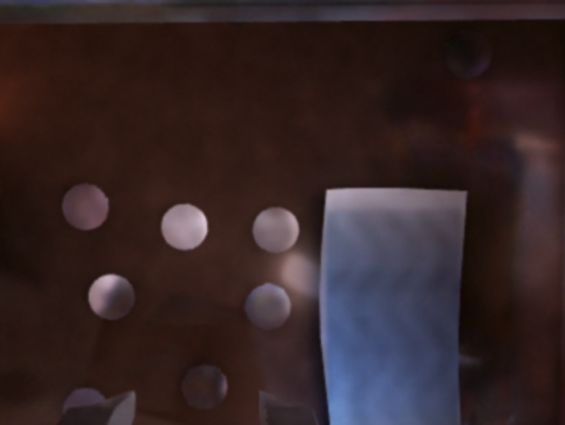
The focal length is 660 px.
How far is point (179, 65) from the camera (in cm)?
34.7
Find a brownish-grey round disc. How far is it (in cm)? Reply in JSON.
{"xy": [209, 393], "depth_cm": 35.6}
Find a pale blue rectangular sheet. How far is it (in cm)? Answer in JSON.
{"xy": [379, 304], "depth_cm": 34.3}
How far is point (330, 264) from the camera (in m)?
0.34
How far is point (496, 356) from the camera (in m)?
0.36
